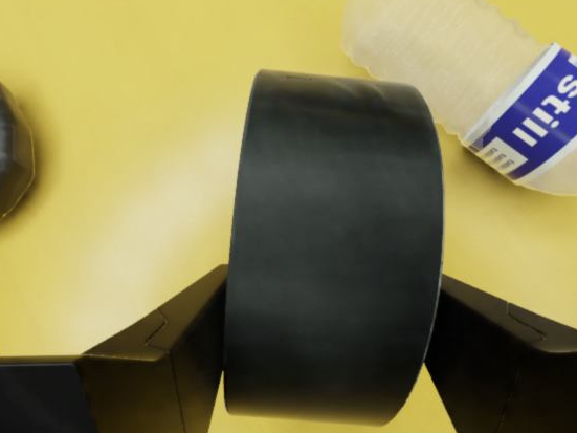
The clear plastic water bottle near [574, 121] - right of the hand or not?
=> yes
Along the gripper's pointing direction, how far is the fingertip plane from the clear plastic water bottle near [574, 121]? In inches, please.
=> 2.9
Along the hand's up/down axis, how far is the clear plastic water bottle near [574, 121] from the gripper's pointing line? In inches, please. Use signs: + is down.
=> -1.6
